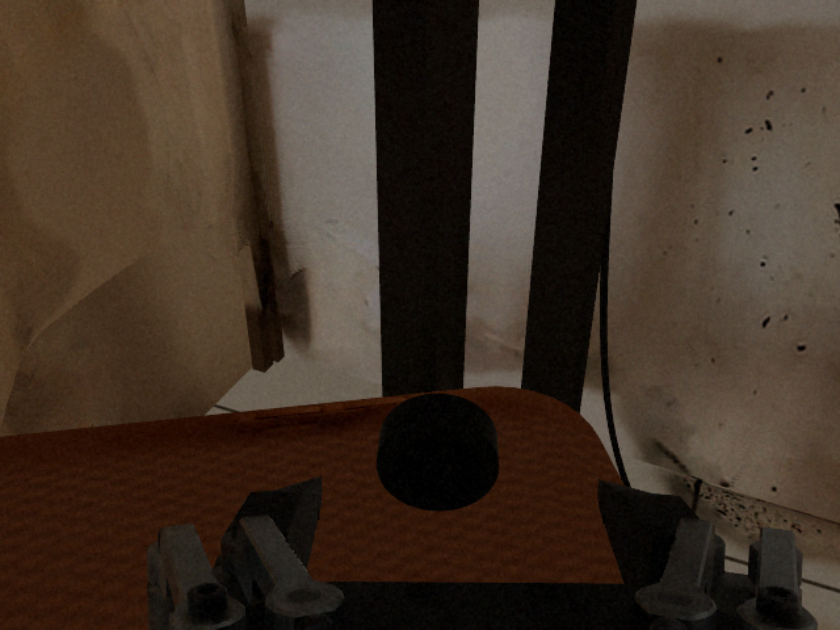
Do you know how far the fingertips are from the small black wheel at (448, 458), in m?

Distance is 0.048 m.

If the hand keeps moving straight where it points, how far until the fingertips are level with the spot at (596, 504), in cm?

That'd be 6.2 cm.

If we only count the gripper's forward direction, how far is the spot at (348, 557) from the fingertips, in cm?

About 4.0 cm along the axis.

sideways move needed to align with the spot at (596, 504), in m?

Just about 0.051 m right.

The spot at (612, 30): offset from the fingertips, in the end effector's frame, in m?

Shift 0.082 m right, 0.165 m up and 0.196 m forward.

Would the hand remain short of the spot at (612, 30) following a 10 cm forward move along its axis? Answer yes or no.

Yes.

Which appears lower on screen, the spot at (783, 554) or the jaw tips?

The spot at (783, 554) is lower in the frame.

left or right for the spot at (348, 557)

Left, no doubt.

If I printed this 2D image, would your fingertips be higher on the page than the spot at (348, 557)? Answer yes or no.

Yes.

